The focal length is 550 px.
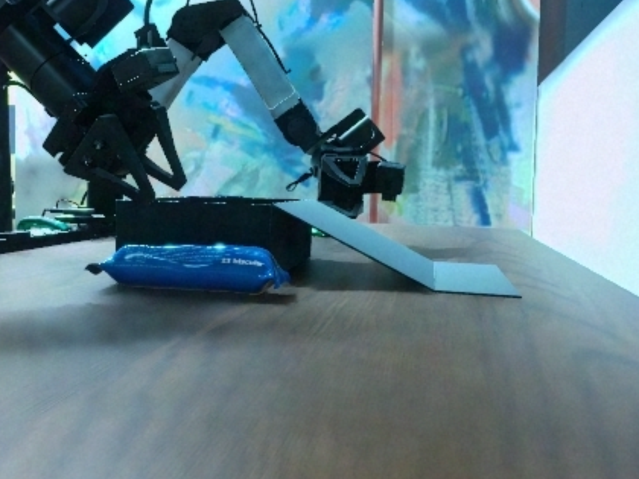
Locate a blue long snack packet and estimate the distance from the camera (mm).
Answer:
[247, 277], 474 mm

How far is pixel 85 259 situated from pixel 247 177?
1.066 metres

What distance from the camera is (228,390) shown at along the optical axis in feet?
0.900

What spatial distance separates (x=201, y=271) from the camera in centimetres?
47.6

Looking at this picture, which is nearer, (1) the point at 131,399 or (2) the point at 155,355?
(1) the point at 131,399

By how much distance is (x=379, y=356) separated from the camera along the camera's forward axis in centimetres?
33.6

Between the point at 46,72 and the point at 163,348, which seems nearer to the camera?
the point at 163,348

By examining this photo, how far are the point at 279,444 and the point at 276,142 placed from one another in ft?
4.999

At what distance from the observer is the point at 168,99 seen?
928 mm

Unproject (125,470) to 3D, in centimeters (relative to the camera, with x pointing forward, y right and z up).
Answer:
(19.6, -6.9, -8.1)

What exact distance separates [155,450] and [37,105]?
1.945 meters

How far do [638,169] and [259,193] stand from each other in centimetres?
113.8

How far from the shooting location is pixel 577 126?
43.44 inches

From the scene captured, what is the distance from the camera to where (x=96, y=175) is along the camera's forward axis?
470 mm

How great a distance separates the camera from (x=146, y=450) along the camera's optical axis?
0.211 m

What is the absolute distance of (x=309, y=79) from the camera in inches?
65.03

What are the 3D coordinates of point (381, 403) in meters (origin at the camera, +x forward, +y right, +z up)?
(0.266, 0.028, -0.076)

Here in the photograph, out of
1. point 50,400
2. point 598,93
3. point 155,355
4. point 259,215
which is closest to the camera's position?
point 50,400
